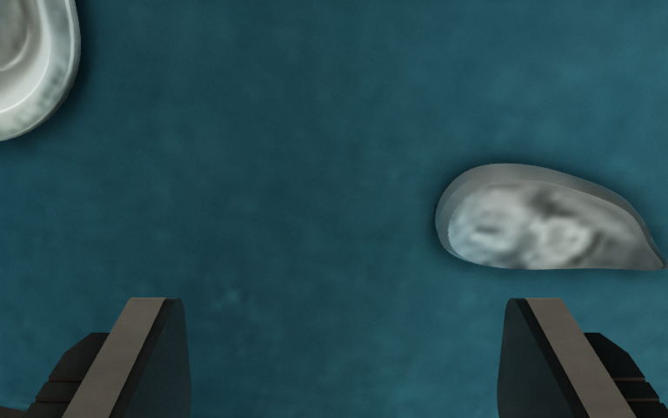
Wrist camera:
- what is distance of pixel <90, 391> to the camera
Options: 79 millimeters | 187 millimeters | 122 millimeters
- 79 millimeters
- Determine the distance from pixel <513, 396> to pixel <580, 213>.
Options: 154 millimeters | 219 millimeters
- 154 millimeters
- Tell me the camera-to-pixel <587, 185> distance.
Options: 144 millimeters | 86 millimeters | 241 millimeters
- 241 millimeters
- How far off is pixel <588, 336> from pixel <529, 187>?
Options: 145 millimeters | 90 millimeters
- 145 millimeters
